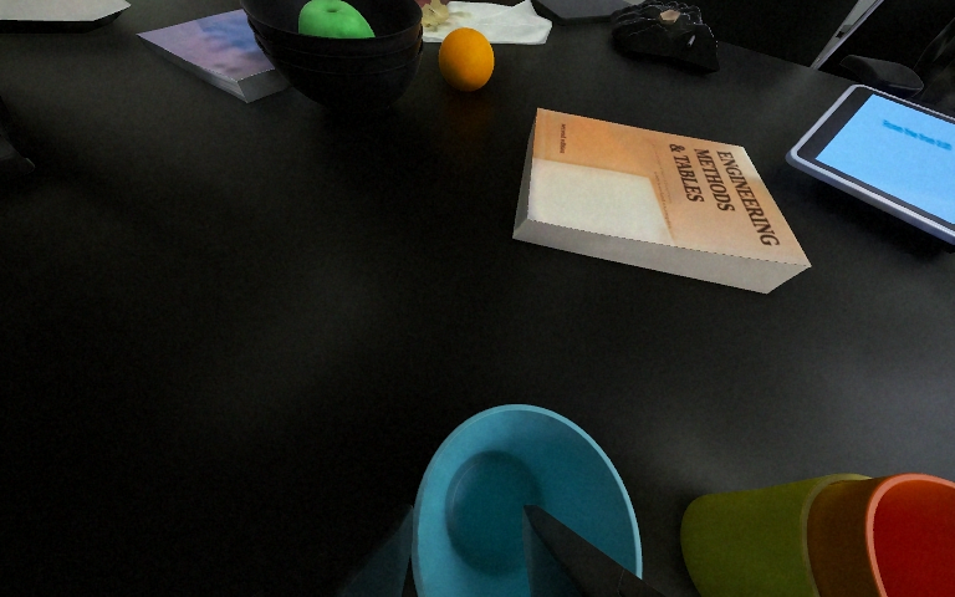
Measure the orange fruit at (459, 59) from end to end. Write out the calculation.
Actual size ≈ 7.2 cm
Endpoints: (439, 59), (493, 59)
Apparent size = 493 - 439 = 54 px
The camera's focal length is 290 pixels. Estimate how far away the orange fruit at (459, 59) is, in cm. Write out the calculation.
Distance from the camera = focal length × actual size / apparent size = 290 × 7.2 / 54 = 38.7 cm
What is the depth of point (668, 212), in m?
0.27
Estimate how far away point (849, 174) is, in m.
0.34
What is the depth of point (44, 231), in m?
0.23
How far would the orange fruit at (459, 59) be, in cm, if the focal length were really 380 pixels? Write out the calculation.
Distance from the camera = focal length × actual size / apparent size = 380 × 7.2 / 54 = 50.7 cm
